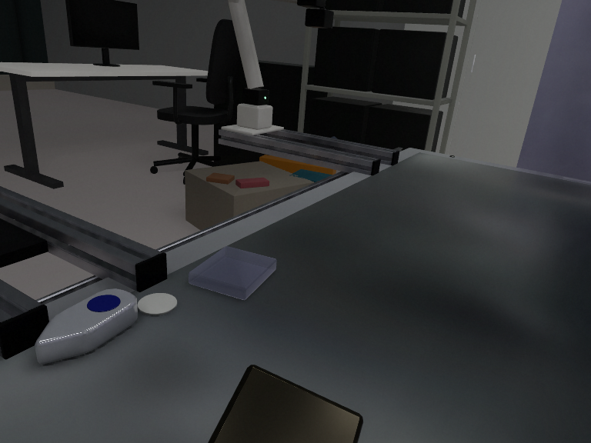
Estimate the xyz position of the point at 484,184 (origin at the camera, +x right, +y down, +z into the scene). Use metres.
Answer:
(0.339, -0.067, 0.773)

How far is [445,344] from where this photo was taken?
32.3 cm

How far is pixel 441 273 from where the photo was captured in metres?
0.432

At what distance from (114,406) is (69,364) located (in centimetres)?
5.0

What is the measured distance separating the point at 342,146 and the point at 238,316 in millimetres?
620

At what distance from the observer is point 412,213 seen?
0.594 meters

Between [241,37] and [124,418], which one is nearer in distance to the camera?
[124,418]

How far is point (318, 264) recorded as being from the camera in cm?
42.8

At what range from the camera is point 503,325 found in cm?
35.4

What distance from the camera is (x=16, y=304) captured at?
28.7cm

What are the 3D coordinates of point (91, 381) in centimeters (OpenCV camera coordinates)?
(-12.4, 9.7, 26.1)

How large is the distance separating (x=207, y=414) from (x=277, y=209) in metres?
0.345

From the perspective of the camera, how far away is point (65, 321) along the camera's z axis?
28.3 centimetres

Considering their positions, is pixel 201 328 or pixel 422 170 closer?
pixel 201 328

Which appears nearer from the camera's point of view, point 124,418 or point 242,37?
point 124,418

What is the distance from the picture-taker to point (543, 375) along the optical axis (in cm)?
30.0

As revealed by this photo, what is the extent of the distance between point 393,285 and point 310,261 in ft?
0.278
